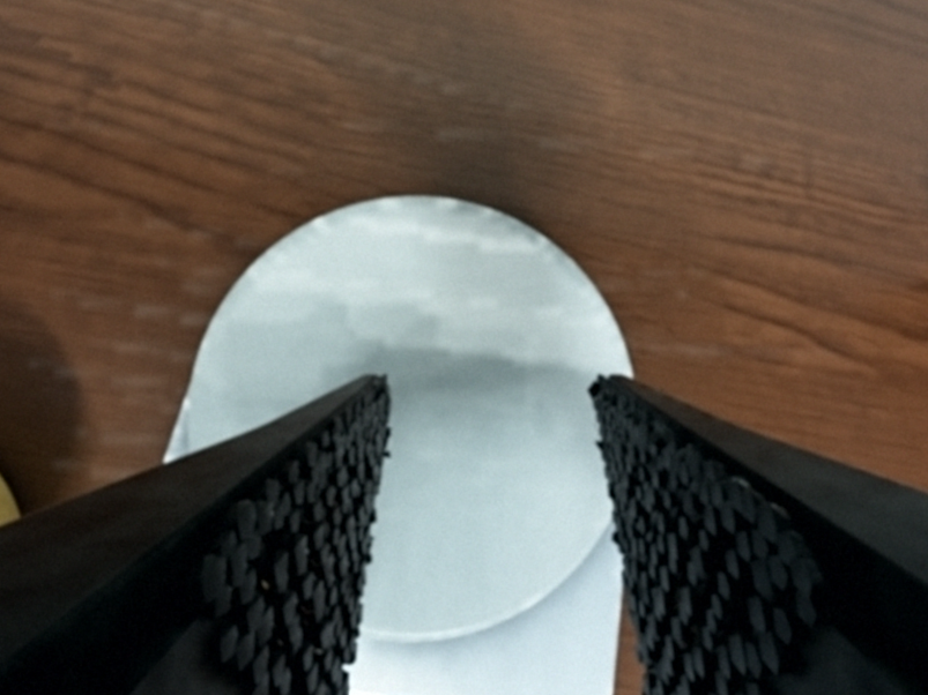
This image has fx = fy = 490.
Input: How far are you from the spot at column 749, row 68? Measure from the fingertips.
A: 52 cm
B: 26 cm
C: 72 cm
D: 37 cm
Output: B
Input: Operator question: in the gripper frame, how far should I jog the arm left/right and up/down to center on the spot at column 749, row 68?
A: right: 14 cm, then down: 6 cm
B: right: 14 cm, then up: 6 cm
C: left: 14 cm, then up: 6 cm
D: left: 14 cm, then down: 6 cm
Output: B
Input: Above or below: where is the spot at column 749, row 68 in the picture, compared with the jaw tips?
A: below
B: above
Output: B
